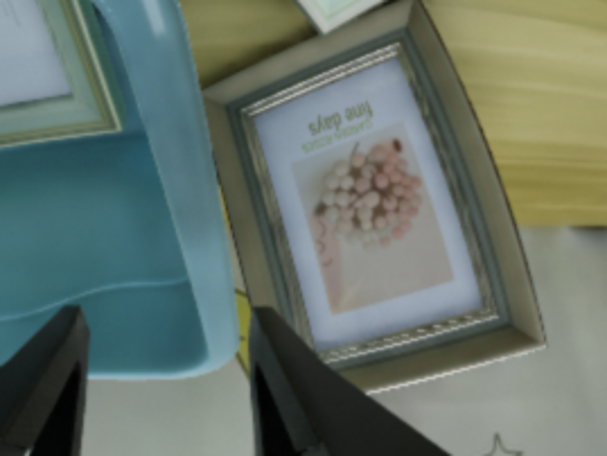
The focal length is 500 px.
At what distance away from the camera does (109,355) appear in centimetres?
22.9

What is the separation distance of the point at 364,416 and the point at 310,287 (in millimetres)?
194

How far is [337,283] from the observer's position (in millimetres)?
266

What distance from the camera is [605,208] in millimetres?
442

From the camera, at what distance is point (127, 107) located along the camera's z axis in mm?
299

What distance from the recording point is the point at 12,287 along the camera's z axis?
24.7 cm

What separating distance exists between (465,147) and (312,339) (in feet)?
0.42

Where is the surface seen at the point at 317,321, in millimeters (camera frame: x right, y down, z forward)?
(8, 50, 267)

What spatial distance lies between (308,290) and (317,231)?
3.2 cm

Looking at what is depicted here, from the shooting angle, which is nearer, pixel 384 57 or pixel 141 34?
pixel 141 34

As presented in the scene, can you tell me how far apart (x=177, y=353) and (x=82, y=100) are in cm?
16.1

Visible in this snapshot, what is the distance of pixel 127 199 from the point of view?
0.28m

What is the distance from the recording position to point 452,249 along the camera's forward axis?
0.25m

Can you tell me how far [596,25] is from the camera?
0.28m

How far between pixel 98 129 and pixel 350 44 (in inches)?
6.29

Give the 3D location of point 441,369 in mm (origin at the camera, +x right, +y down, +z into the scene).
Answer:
(69, 66, 231)

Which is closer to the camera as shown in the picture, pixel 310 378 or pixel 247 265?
pixel 310 378

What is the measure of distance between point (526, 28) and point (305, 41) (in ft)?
0.48

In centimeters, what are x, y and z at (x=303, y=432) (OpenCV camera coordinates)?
(0.1, 3.3, 7.6)

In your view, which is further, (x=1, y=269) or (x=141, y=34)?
(x=1, y=269)

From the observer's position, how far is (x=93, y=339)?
0.766 feet
